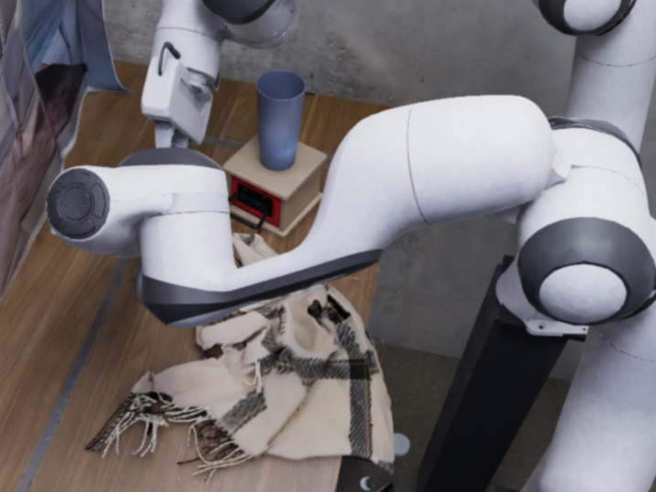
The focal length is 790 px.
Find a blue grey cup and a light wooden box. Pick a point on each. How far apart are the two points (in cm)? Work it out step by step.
Blue grey cup: pixel (286, 112), depth ≈ 139.4 cm
Light wooden box: pixel (291, 182), depth ≈ 149.5 cm
Difference across the image ≈ 10.6 cm
Depth difference = 149.5 - 139.4 = 10.1 cm
Straight-line distance = sqrt(difference across the image^2 + depth difference^2) = sqrt(10.6^2 + 10.1^2) = 14.6 cm
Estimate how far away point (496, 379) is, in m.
1.592
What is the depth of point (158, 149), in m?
0.807
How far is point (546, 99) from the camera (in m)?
1.740
